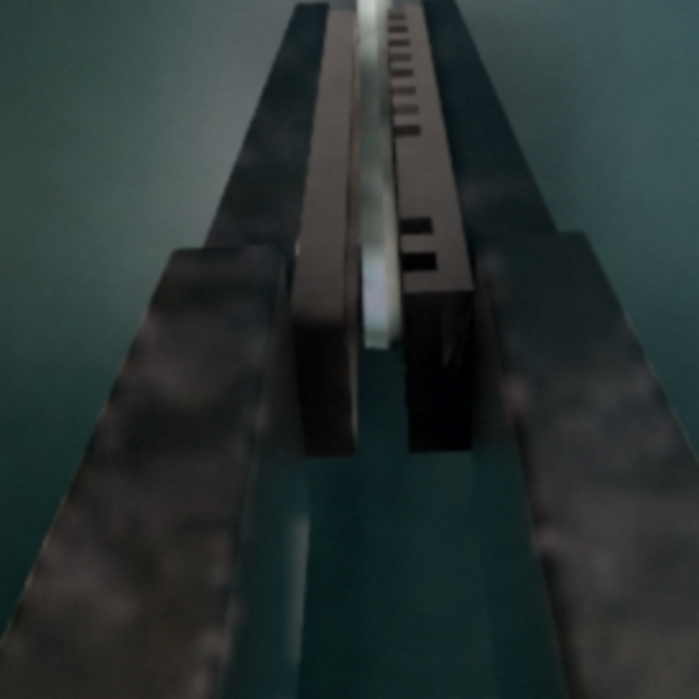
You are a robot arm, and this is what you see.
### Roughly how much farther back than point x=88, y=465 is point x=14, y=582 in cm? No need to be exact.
8 cm

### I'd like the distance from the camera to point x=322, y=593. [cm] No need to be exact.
11 cm

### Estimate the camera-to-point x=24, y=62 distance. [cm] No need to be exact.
10 cm

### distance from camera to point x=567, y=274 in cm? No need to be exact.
4 cm

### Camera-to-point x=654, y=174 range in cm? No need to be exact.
10 cm

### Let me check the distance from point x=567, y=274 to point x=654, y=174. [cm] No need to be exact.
7 cm

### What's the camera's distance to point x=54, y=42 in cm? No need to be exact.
10 cm

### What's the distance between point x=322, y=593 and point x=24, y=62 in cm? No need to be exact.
7 cm

